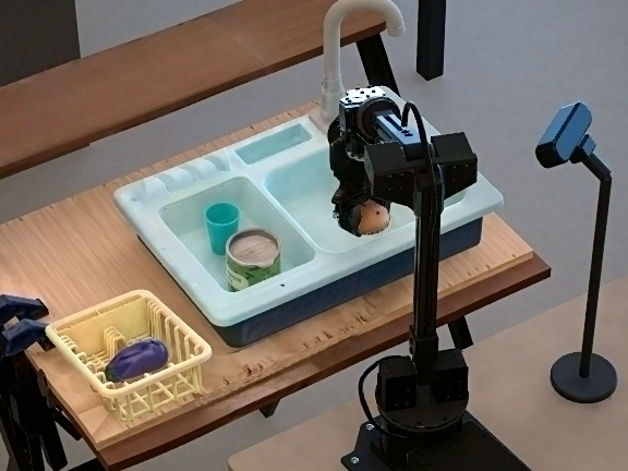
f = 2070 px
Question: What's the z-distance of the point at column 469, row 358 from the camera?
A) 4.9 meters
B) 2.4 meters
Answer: B)

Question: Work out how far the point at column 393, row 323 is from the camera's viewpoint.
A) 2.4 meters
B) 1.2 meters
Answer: A)

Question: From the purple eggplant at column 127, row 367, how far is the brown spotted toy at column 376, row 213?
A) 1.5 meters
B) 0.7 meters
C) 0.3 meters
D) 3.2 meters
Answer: C)

